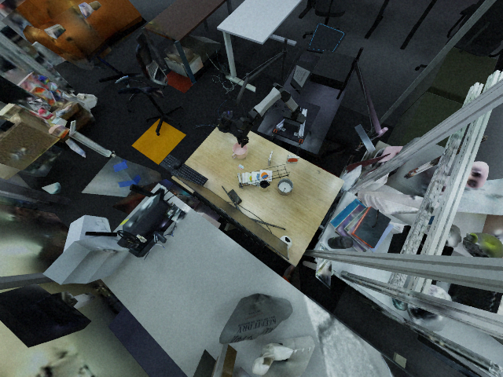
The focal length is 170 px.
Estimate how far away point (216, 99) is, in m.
2.725
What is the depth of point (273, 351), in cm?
81.2
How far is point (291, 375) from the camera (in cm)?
78.8
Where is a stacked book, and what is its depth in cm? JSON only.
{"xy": [365, 222], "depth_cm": 110.1}
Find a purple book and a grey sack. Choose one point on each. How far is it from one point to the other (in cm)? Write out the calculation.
Purple book: pixel (339, 229), depth ≈ 116.6 cm
Grey sack: pixel (251, 325), depth ≈ 79.1 cm
Difference across the image ≈ 70.7 cm
Depth difference = 116.6 − 79.1 = 37.5 cm
Distance = √(difference across the image² + depth difference²) = √(70.7² + 37.5²) = 80.0 cm
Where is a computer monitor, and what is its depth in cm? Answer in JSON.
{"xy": [204, 200], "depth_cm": 93.5}
